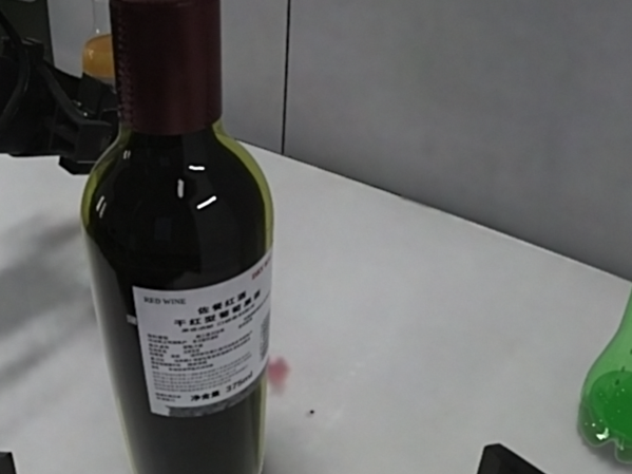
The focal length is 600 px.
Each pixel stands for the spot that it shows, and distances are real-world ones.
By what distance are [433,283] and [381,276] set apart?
35 mm

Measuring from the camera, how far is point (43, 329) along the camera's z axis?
33.0cm

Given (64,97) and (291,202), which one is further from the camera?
(291,202)

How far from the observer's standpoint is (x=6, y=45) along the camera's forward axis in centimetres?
29.3

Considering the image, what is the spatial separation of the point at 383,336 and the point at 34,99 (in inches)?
9.39

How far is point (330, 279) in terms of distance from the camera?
393mm

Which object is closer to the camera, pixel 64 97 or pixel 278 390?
pixel 64 97

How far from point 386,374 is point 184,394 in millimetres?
163

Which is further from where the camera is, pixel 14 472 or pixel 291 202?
pixel 291 202

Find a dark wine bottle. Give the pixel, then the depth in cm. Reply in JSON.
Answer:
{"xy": [166, 322], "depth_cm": 17.0}

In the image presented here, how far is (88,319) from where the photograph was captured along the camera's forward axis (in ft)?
1.122

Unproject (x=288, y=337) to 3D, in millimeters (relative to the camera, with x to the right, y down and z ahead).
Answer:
(-15, 58, 347)

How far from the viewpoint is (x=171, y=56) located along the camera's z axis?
0.140 metres

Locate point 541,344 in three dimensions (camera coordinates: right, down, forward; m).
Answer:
(0.139, 0.067, 0.352)

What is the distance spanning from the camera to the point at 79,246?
15.71 inches

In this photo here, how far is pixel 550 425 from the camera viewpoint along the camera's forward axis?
30.1 cm

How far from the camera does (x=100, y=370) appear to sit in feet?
1.021
